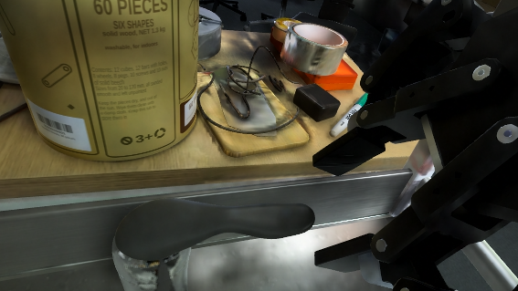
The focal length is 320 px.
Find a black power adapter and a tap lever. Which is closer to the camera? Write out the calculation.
Black power adapter: pixel (329, 107), depth ≈ 46.0 cm
Tap lever: pixel (177, 230), depth ≈ 18.0 cm
Depths: 18.0 < 46.0
Closer: tap lever
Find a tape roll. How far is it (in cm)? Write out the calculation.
Location: (323, 53)
Opposite edges: (285, 39), (341, 58)
Size in pixels = sqrt((341 - 285)^2 + (58 - 39)^2) = 59 px
Real size ≈ 9.6 cm
Distance = focal length * real size / size in pixels = 320 * 9.6 / 59 = 52.1 cm
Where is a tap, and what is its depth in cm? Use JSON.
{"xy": [145, 277], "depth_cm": 18.2}
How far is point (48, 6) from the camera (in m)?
0.237
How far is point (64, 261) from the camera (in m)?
0.259
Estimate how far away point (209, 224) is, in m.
0.182
